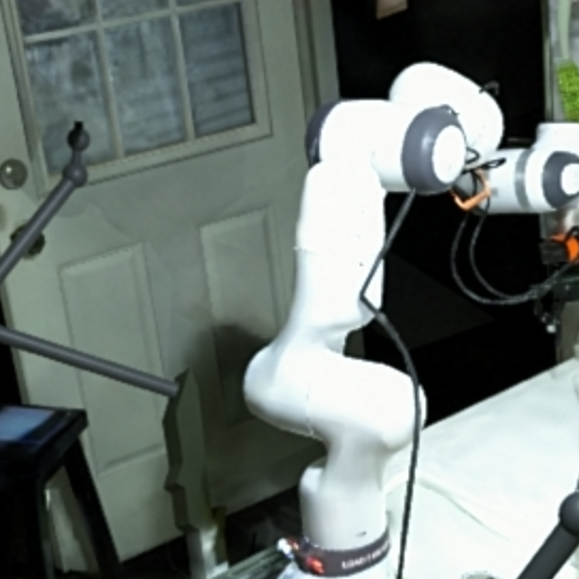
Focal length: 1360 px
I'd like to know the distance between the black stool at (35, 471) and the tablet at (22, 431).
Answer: ~0.5 ft
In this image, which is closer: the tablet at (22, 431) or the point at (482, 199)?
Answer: The point at (482, 199)
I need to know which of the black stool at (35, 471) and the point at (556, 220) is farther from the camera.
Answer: The black stool at (35, 471)
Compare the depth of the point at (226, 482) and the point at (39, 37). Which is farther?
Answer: The point at (226, 482)
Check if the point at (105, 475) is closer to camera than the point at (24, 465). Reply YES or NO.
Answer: NO
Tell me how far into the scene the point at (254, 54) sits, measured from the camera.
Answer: ~10.4 ft
